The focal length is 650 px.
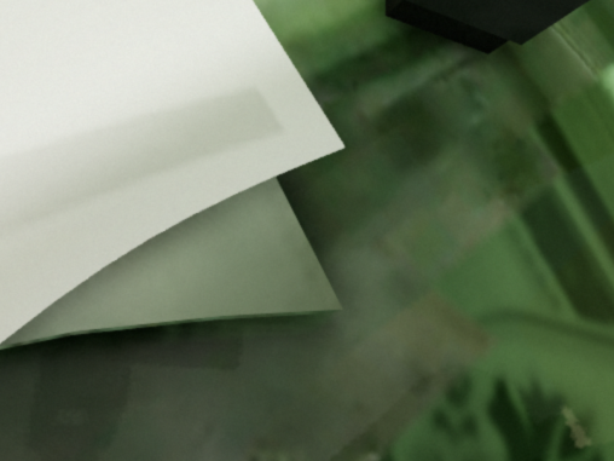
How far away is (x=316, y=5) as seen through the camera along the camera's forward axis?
0.601 ft

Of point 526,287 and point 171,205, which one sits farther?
point 526,287

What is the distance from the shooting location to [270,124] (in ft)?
0.391

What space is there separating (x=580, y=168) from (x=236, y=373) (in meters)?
0.140

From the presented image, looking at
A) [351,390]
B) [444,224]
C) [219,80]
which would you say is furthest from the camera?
[444,224]

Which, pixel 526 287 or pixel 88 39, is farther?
pixel 526 287

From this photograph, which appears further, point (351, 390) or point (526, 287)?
point (526, 287)

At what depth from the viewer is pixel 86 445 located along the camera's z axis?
0.130 meters

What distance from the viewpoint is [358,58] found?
0.186 metres

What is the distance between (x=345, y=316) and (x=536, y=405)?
6.6cm

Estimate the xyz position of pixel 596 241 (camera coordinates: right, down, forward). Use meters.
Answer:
(0.096, 0.004, 0.214)

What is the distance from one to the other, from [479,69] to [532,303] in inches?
2.96

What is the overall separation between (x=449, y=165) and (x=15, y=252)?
133mm

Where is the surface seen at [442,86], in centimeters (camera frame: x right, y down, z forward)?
(4.1, -4.4, 19.8)

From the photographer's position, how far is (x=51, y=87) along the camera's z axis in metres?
0.102

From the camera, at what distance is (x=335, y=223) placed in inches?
6.66

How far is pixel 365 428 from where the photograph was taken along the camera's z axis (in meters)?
0.159

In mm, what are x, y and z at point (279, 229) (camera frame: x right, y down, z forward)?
(-6, 0, 145)

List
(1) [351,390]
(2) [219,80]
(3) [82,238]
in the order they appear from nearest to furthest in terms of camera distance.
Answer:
(3) [82,238] → (2) [219,80] → (1) [351,390]

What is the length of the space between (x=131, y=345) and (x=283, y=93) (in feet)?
0.202

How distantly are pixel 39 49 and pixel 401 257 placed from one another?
4.16 inches

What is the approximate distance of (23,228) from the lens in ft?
0.297

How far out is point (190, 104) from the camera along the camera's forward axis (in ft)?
0.371
